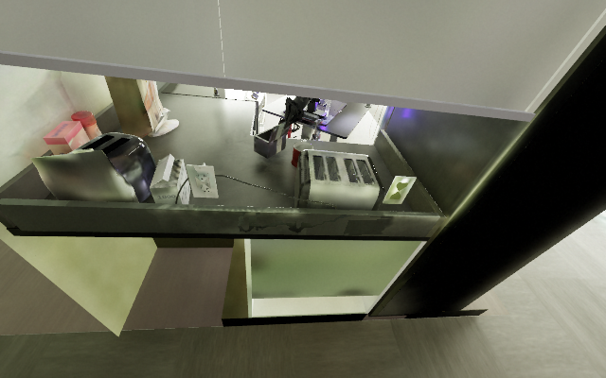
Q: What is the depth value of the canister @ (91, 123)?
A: In camera coordinates, the canister @ (91, 123) has a depth of 85.8 cm.
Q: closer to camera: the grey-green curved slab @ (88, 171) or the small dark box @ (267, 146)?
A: The grey-green curved slab @ (88, 171) and the small dark box @ (267, 146) differ in depth, and the closer of them is the grey-green curved slab.
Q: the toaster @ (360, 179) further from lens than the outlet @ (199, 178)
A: yes
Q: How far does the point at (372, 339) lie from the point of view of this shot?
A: In this image, the depth of the point at (372, 339) is roughly 136.0 cm.
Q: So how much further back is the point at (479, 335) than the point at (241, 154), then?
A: Relative to the camera, the point at (479, 335) is deeper than the point at (241, 154) by 37.0 cm.
